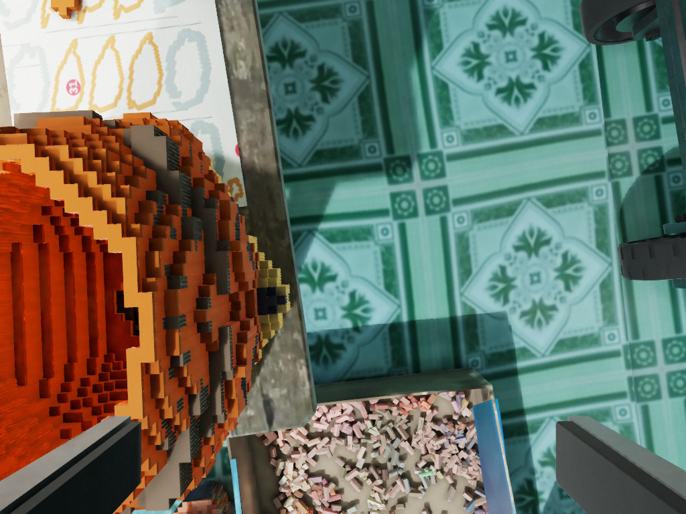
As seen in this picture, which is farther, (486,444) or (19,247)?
(486,444)

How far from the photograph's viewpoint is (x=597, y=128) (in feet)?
2.311

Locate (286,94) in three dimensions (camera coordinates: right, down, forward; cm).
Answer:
(-8.0, -23.1, 71.0)

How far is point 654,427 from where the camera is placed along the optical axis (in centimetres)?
69.8

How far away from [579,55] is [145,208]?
27.05 inches

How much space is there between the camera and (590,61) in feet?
2.321

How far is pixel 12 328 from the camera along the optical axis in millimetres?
318

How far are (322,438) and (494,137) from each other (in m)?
0.483

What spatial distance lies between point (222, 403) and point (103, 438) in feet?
0.657

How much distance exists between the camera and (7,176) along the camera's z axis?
0.843 feet

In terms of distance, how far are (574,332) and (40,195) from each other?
65.3cm

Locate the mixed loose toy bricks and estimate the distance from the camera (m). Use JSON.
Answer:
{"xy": [401, 482], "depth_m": 0.676}

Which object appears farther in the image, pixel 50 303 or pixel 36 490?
pixel 50 303

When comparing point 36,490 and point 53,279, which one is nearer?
point 36,490

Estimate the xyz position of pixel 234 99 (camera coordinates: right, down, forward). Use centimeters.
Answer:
(-8.6, -12.6, 40.0)

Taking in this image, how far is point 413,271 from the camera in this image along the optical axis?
27.57 inches

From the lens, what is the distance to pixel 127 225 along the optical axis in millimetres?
223

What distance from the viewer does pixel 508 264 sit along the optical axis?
69.9 centimetres
